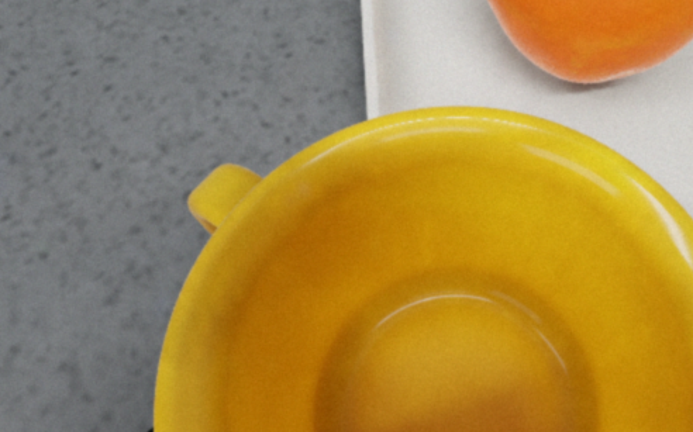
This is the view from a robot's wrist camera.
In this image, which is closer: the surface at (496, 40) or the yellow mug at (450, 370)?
The yellow mug at (450, 370).

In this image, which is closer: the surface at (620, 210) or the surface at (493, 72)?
The surface at (620, 210).

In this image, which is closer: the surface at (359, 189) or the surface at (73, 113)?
The surface at (359, 189).

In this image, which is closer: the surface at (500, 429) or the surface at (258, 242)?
The surface at (258, 242).

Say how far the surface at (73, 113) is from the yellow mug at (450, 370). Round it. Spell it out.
Seventeen centimetres.

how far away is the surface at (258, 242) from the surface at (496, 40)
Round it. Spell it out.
Fifteen centimetres.

